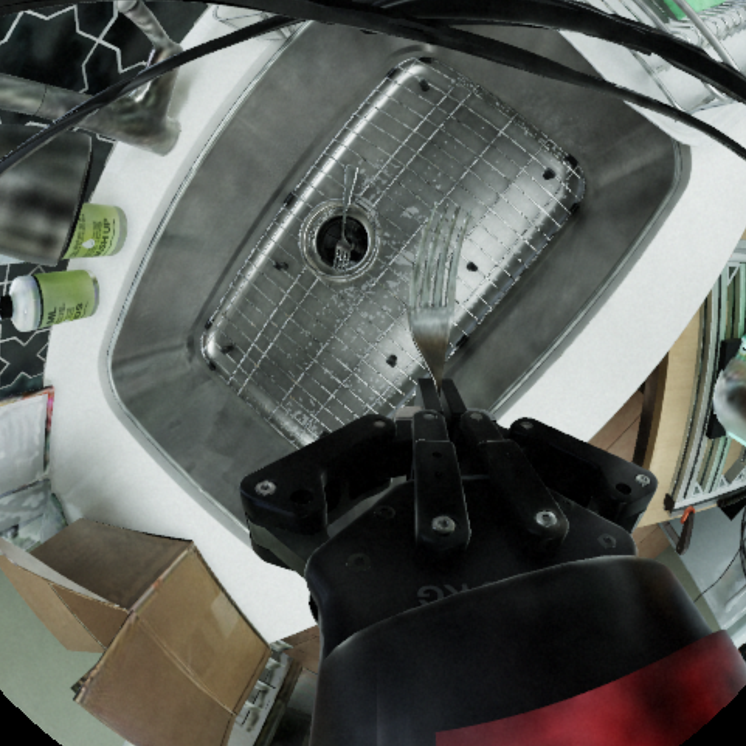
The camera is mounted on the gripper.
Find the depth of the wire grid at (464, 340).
Approximately 50.9 centimetres.
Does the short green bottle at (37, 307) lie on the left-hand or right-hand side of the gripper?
Left.
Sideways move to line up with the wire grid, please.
Right 10.1 centimetres.
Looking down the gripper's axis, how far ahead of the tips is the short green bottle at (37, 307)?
Approximately 10.8 centimetres.
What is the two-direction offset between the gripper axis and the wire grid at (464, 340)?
Right 10.1 centimetres / down 7.4 centimetres.
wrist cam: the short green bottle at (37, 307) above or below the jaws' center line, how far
Up 3.1 centimetres.
